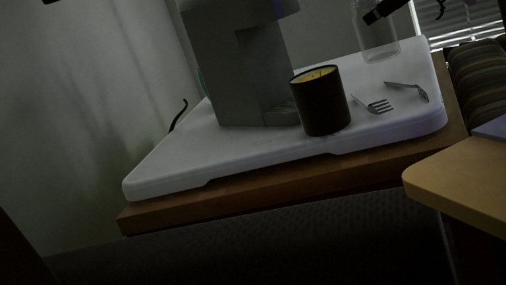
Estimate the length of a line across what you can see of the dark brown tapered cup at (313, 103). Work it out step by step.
Actual size ≈ 8.5 cm
Edges: (296, 109), (345, 94)
Size in the image = √((345 − 296)² + (109 − 94)²) = 51 px
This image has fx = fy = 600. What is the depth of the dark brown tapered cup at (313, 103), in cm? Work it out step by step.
Distance = focal length × actual size ÷ size in the image = 600 × 8.5 ÷ 51 = 100.0 cm
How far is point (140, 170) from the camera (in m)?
1.177
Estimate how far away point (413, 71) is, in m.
1.194
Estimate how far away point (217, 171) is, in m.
1.064
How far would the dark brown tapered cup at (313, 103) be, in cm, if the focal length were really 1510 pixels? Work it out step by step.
Distance = focal length × actual size ÷ size in the image = 1510 × 8.5 ÷ 51 = 251.7 cm
